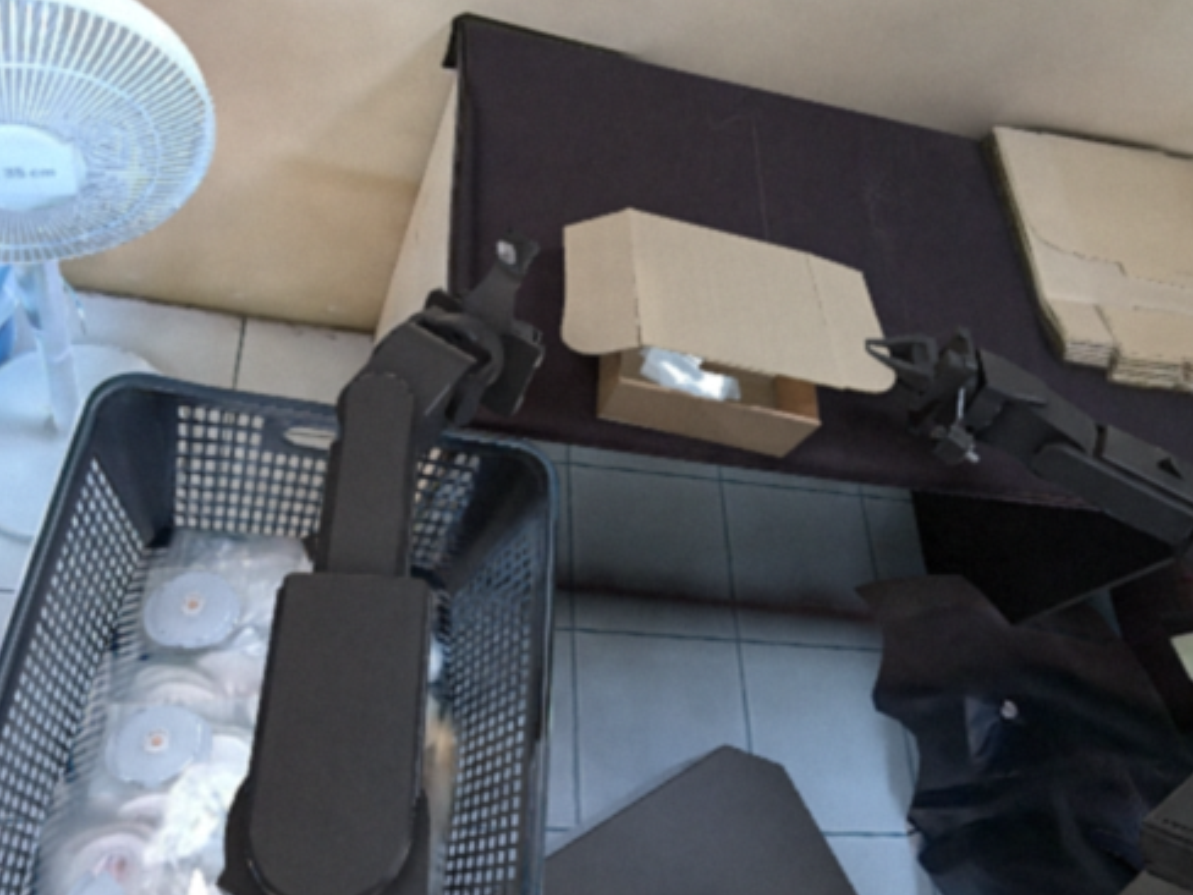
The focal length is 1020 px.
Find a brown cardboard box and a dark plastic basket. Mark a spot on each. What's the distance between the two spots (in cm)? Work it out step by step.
Brown cardboard box: at (671, 272), depth ≈ 100.2 cm
Dark plastic basket: at (140, 448), depth ≈ 96.5 cm
Difference in the image plane ≈ 53.4 cm
Depth difference = 100.2 − 96.5 = 3.7 cm
Total distance = √(difference in the image plane² + depth difference²) = √(53.4² + 3.7²) = 53.5 cm
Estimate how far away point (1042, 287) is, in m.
1.265
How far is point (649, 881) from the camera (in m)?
1.290
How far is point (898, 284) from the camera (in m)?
1.230
